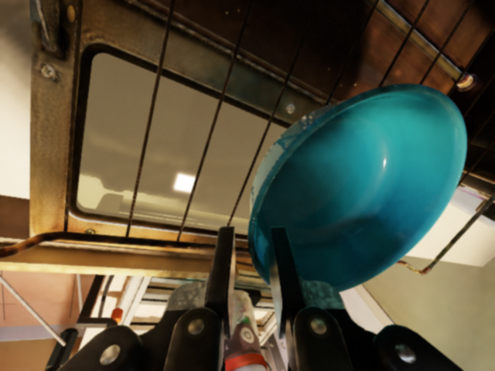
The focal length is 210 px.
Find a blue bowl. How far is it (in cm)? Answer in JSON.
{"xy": [343, 195], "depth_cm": 14.2}
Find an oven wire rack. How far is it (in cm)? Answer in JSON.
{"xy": [95, 237], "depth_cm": 10.6}
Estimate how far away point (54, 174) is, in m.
0.16
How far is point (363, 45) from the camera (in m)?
0.18
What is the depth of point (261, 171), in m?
0.09
